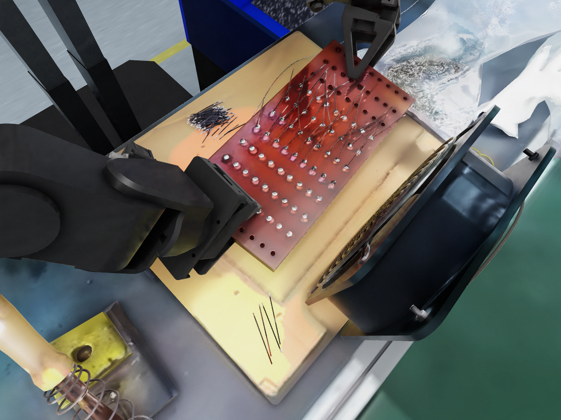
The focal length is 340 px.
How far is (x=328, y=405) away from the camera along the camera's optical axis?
0.38 m

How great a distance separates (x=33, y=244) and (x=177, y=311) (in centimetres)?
24.1

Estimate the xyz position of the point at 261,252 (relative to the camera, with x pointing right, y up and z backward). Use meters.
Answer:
(-0.021, -0.047, -0.384)

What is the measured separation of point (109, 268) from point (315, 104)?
0.33 meters

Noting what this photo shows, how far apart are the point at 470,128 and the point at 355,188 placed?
0.636 feet

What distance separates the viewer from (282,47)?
577 mm

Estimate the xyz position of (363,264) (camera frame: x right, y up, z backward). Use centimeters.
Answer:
(5.6, -3.7, -22.9)

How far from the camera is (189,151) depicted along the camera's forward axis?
485 millimetres

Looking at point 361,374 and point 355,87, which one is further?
point 355,87

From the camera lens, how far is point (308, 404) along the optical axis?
38.1 centimetres

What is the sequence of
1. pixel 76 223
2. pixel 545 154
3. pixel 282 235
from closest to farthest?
1. pixel 76 223
2. pixel 545 154
3. pixel 282 235

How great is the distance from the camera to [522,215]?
50.3 centimetres

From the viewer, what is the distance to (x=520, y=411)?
40.0cm

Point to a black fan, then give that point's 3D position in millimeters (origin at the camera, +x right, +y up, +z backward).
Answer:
[442, 239], at (118, -21, -251)

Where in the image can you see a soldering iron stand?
(144, 376)

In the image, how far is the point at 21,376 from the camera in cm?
37.0

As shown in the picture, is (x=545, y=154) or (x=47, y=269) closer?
(x=545, y=154)

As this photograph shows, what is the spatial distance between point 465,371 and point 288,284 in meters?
0.24

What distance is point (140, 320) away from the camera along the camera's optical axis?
0.40m

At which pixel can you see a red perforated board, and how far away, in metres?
[346,120], 0.458 metres
